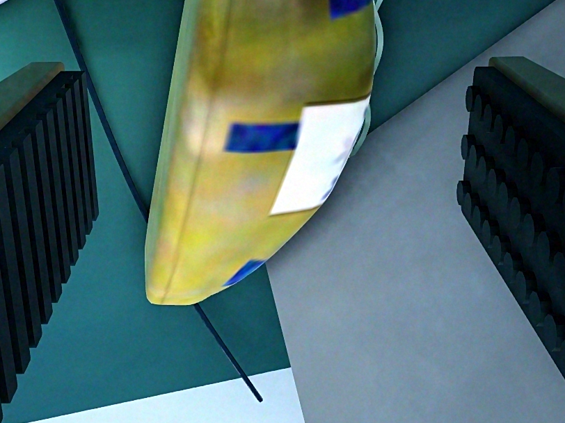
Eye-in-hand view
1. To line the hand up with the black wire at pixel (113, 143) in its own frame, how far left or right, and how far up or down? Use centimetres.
left: 3.3 centimetres, down: 2.1 centimetres
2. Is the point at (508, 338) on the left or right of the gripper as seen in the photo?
right
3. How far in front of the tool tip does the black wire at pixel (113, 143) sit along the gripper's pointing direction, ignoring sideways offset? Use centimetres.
6.2 centimetres
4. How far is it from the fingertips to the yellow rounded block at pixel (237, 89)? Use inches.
1.2 inches
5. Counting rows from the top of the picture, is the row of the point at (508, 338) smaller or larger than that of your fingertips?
larger
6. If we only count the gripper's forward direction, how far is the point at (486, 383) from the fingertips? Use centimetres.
1.0 centimetres
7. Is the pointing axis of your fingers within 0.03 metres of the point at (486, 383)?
nope
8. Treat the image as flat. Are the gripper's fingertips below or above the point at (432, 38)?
below
